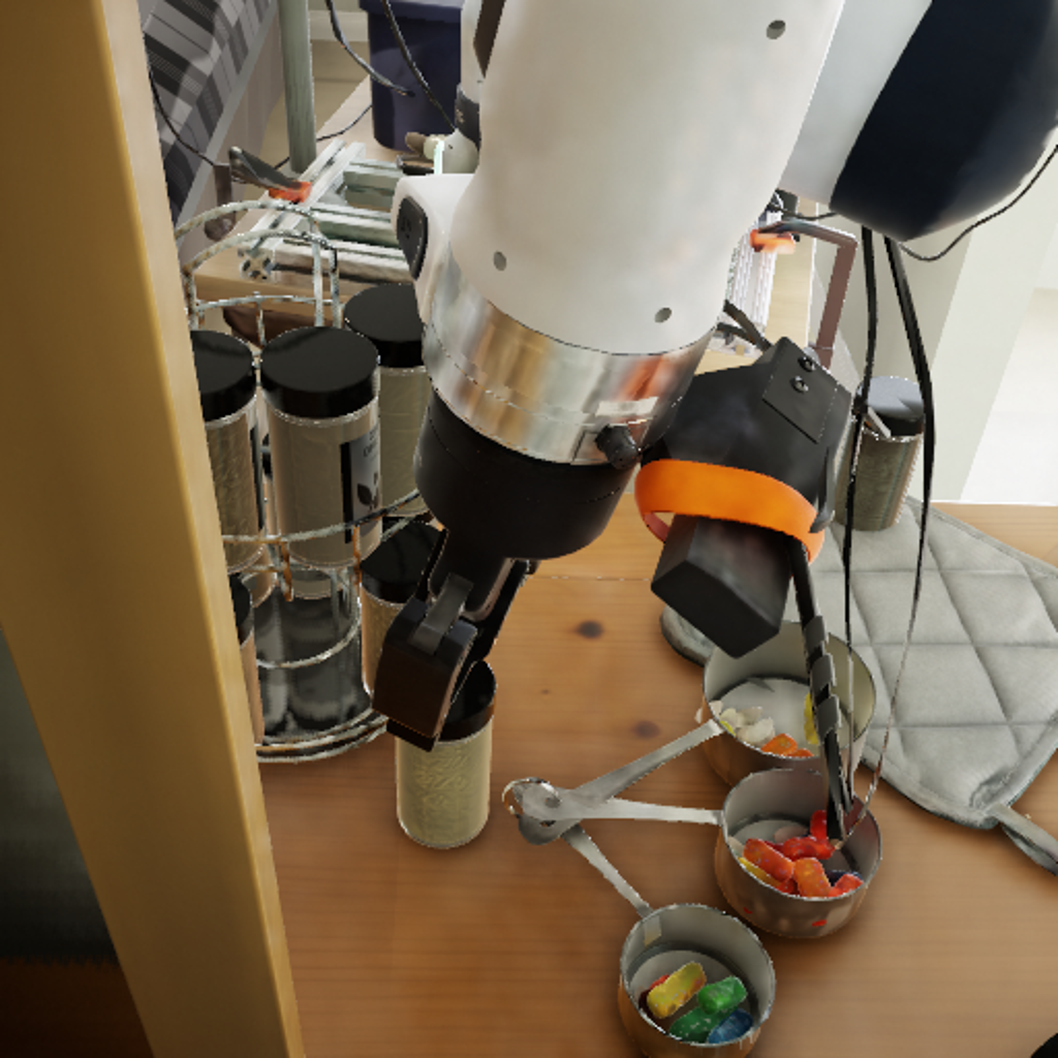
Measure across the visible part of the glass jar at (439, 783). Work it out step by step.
Physical span ≈ 4.2 cm
Endpoints: (396, 783), (489, 783)
Span in pixels = 489 - 396 = 93 px
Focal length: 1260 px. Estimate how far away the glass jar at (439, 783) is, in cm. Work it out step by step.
Distance = focal length * physical span / span in pixels = 1260 * 4.2 / 93 = 56.9 cm
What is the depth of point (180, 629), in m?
0.26
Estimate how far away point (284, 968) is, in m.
0.39
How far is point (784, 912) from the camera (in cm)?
54.6
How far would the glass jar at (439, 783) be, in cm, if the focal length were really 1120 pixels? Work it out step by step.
Distance = focal length * physical span / span in pixels = 1120 * 4.2 / 93 = 50.6 cm
